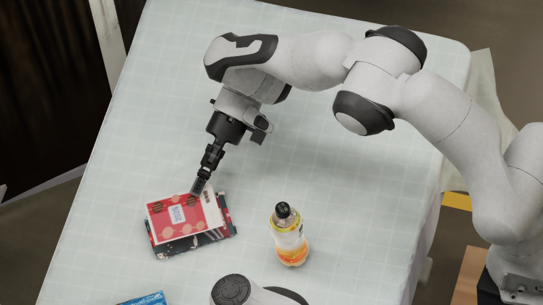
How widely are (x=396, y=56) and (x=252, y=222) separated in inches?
25.21

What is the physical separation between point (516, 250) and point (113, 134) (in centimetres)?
93.2

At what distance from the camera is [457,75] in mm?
4604

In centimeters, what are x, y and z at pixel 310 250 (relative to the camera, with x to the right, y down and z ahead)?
(7.9, 19.7, 444.1)

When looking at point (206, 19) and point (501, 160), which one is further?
point (206, 19)

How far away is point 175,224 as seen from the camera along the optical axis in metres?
4.433

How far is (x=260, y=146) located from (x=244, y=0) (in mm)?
365

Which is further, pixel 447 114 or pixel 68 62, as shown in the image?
pixel 68 62

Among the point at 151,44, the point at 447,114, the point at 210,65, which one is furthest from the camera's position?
the point at 151,44

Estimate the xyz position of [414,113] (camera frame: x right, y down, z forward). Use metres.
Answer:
(0.256, -0.071, 3.951)

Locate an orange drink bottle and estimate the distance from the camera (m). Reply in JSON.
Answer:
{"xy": [286, 247], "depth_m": 4.347}

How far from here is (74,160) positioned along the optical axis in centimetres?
534.5

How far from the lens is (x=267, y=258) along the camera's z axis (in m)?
4.442

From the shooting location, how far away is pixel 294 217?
4283 mm

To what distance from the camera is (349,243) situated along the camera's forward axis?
14.564 ft

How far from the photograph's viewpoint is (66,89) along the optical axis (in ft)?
16.579

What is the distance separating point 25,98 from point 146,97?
0.462 meters

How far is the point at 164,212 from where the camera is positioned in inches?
174.69
